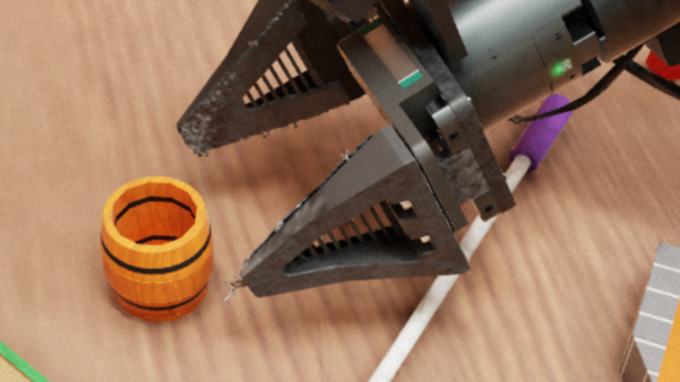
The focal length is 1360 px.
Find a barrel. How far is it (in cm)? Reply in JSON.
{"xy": [173, 229], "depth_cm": 54.6}
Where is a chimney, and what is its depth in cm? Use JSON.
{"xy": [678, 351], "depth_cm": 50.1}
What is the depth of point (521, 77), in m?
0.487
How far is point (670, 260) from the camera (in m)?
0.528
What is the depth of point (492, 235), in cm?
56.9
